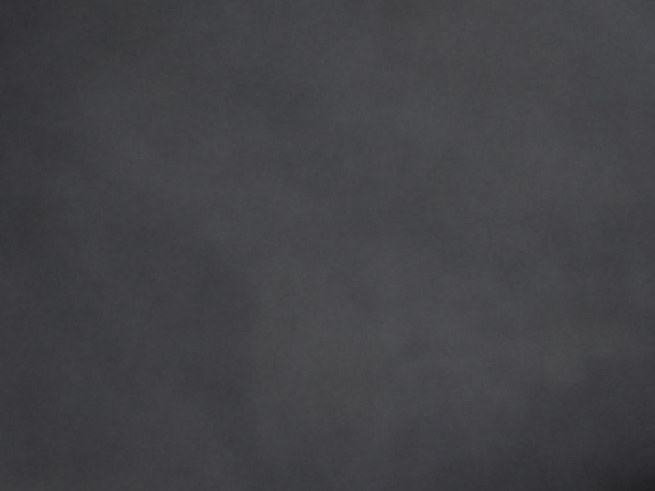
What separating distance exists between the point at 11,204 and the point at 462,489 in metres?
0.06

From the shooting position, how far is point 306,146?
0.559ft

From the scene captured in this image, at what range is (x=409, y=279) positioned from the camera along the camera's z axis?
0.17 meters

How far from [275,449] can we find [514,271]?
32mm

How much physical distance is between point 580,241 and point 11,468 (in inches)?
2.58

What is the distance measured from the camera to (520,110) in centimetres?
17.4

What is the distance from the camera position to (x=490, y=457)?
176 millimetres

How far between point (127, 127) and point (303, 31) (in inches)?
0.82

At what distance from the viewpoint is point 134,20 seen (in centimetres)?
16.6

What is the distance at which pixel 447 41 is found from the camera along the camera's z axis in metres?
0.17

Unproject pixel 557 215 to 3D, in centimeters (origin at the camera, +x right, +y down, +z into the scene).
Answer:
(2.5, -0.3, 17.6)

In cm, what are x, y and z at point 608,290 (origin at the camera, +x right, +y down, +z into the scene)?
(3.1, 0.5, 17.7)

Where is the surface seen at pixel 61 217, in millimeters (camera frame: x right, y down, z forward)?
(-27, -3, 166)

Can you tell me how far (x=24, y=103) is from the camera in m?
0.17

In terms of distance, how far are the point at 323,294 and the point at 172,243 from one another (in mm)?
17

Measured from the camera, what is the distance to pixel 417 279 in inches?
6.82

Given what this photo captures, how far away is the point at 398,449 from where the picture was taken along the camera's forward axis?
0.17 metres
